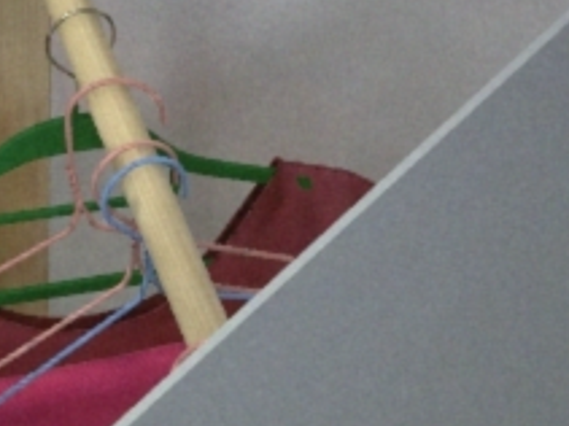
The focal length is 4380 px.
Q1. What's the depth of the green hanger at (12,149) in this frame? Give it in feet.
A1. roughly 8.4 ft

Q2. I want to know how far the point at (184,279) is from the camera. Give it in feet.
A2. roughly 7.7 ft

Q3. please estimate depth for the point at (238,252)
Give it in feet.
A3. roughly 8.4 ft

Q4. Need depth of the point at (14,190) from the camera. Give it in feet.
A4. roughly 9.1 ft

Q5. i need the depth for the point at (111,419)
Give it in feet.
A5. roughly 8.6 ft

